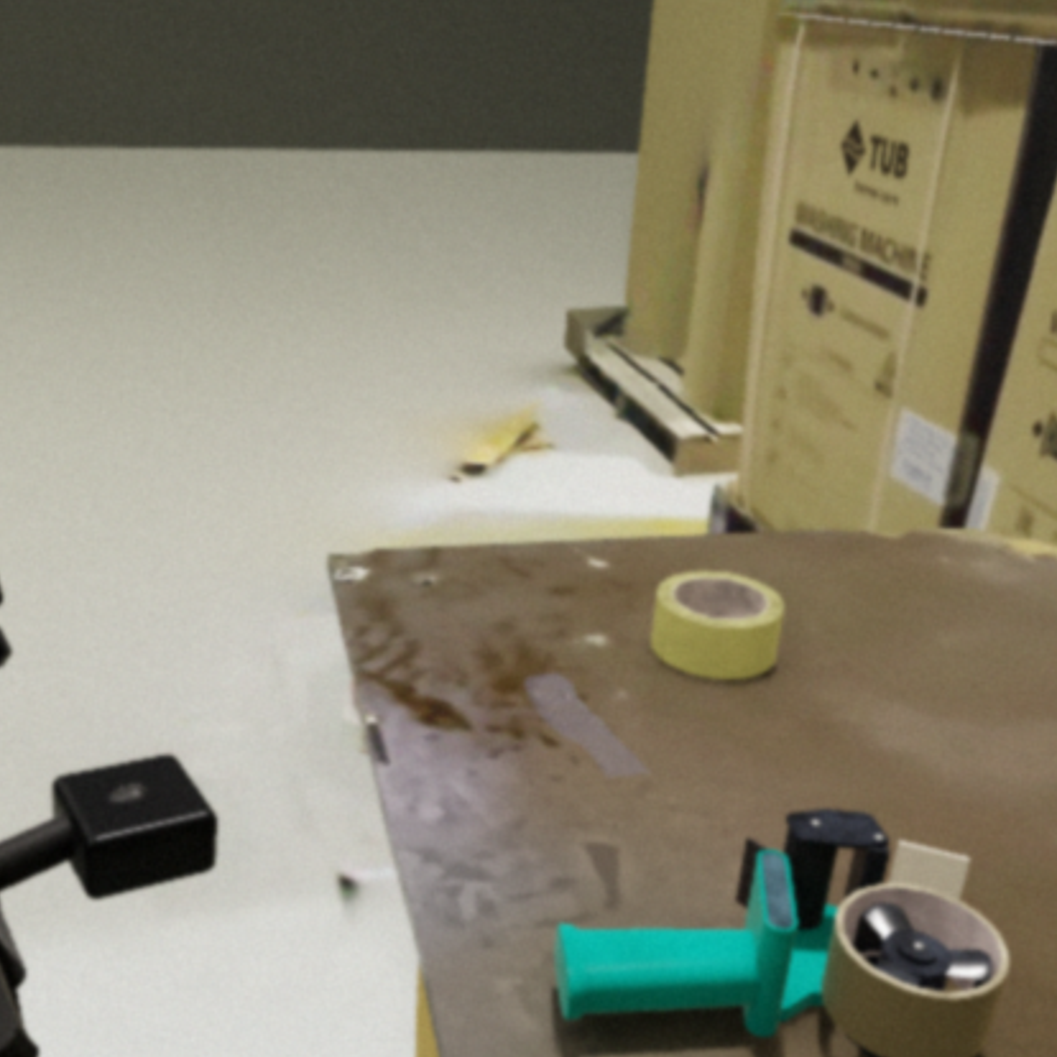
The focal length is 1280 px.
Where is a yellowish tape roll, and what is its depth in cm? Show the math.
Pixel: (695, 634)
Opposite edges: (654, 617), (780, 633)
Span in pixels = √((780 - 654)² + (633 - 617)²) = 127 px
Actual span ≈ 10.0 cm
Distance = focal length · actual span / span in pixels = 1280 · 10.0 / 127 = 100.8 cm
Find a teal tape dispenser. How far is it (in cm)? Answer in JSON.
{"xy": [685, 974], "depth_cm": 65.9}
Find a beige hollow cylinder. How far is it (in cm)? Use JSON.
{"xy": [864, 997], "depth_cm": 63.3}
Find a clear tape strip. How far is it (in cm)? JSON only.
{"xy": [580, 728], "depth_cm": 93.9}
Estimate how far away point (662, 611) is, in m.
1.028
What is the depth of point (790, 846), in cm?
72.3
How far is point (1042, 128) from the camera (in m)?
1.851
